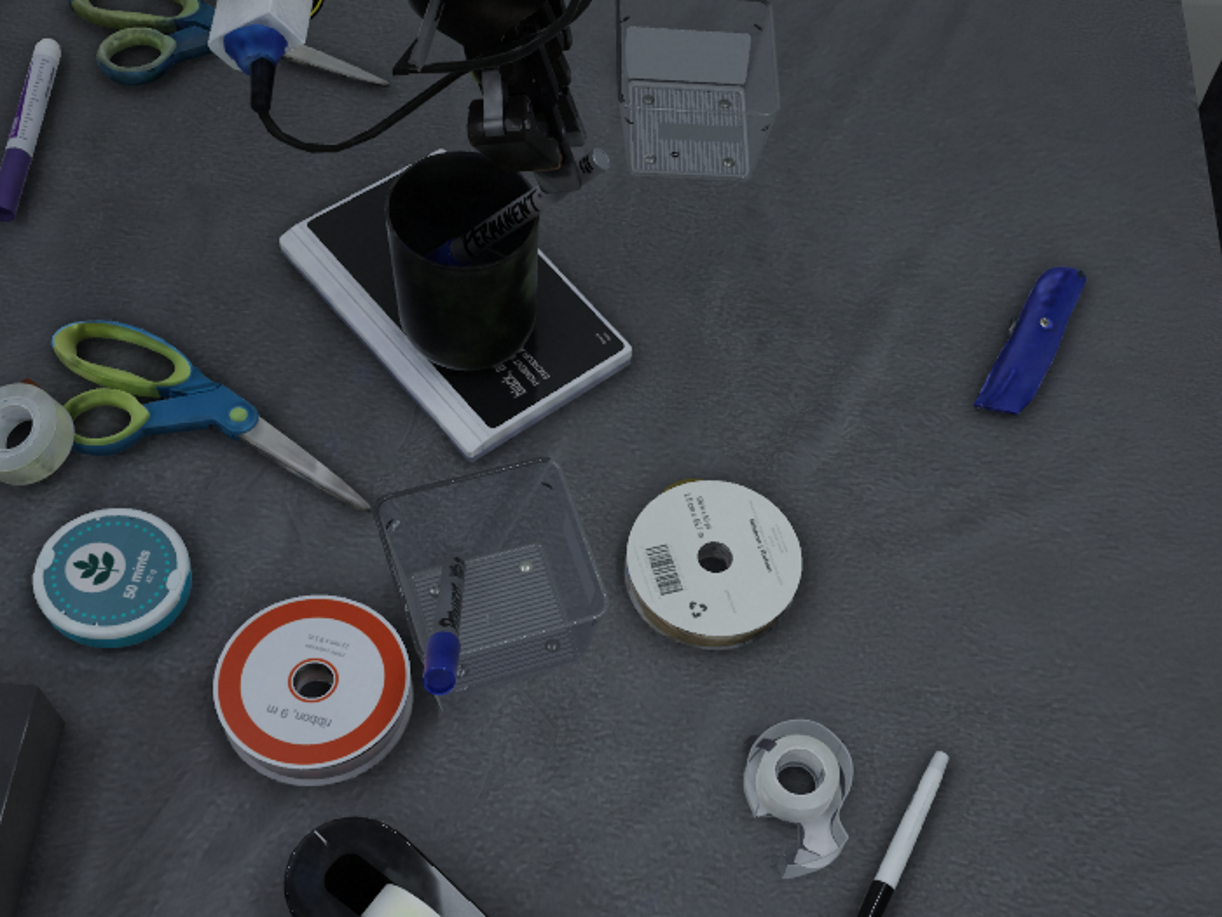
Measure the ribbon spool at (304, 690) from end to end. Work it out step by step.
Physical size: about 10.1 cm
Opposite edges: (212, 690), (413, 690)
Size in pixels = 413 - 212 = 201 px
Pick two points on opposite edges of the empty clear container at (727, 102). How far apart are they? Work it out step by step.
Physical size: about 10.1 cm
Opposite edges: (617, 90), (780, 90)
Size in pixels = 780 - 617 = 163 px
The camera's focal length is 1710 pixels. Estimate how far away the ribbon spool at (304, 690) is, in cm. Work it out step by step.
Depth = focal length * physical size / size in pixels = 1710 * 10.1 / 201 = 85.9 cm
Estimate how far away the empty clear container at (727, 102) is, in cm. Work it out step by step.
Depth = focal length * physical size / size in pixels = 1710 * 10.1 / 163 = 106.0 cm
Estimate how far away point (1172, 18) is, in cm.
127.5
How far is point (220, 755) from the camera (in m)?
0.892
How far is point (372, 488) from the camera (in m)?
0.983
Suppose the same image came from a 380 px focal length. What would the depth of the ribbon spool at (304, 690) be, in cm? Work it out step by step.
Depth = focal length * physical size / size in pixels = 380 * 10.1 / 201 = 19.1 cm
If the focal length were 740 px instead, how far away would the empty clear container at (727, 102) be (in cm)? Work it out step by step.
Depth = focal length * physical size / size in pixels = 740 * 10.1 / 163 = 45.9 cm
